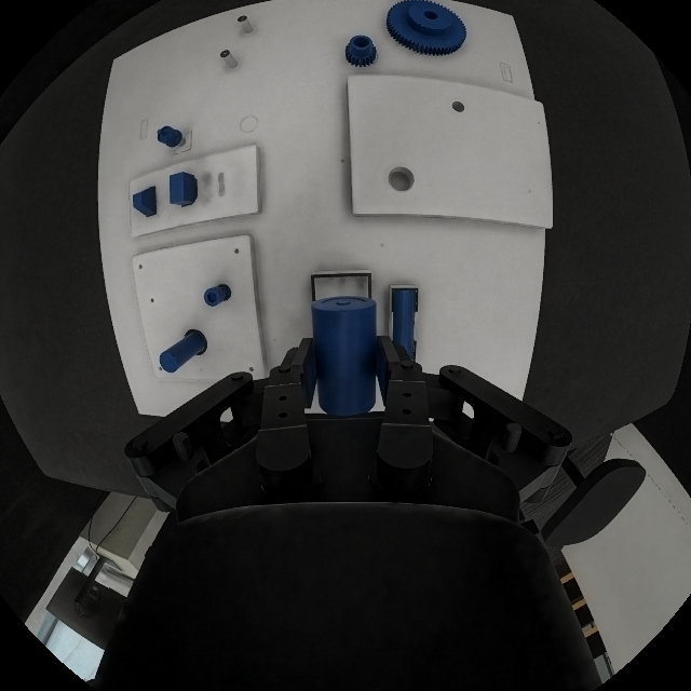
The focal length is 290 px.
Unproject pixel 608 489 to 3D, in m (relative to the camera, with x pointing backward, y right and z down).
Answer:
(-0.680, 0.977, 0.535)

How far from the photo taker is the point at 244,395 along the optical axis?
0.105m

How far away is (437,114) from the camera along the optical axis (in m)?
0.147

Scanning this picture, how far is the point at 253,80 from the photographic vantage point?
149 mm

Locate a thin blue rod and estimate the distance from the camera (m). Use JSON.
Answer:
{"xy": [401, 319], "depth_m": 0.197}

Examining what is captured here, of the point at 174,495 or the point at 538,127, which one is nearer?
the point at 174,495

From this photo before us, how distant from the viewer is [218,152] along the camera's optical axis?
0.163 metres

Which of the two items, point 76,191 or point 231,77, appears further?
point 76,191

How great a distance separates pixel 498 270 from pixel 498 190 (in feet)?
0.199

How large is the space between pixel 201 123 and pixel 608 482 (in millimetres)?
1337

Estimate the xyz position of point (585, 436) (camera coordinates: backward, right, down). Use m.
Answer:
(-0.261, 0.292, 0.111)

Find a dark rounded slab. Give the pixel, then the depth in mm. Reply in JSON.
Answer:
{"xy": [566, 523], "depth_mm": 731}

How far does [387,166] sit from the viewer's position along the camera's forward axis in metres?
0.163

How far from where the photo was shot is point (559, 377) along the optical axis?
0.766ft

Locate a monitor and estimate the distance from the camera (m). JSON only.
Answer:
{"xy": [98, 565], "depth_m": 0.814}

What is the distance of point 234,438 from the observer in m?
0.104

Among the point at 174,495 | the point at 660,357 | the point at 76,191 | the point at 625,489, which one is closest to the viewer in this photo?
the point at 174,495

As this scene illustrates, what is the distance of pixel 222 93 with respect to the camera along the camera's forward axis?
0.152 metres

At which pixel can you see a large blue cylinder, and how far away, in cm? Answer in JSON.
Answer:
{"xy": [340, 344], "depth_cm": 13.7}

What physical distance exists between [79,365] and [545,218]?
1.587ft

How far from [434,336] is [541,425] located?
0.486ft
